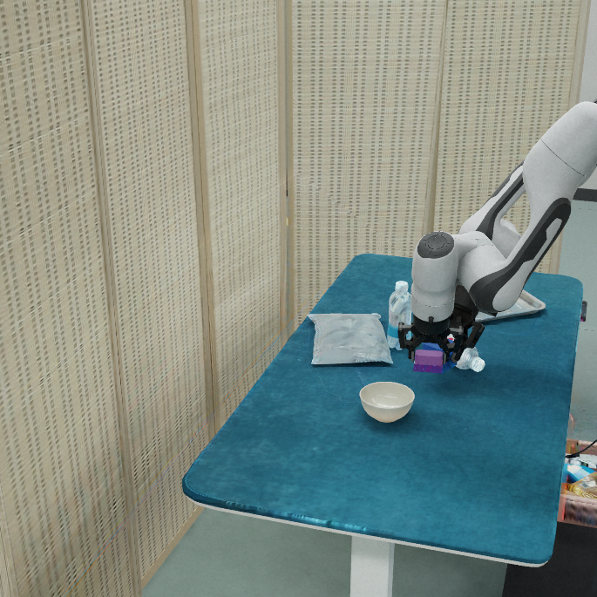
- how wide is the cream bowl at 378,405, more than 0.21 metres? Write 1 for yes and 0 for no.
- 0
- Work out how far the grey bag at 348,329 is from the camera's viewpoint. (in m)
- 2.4 metres.
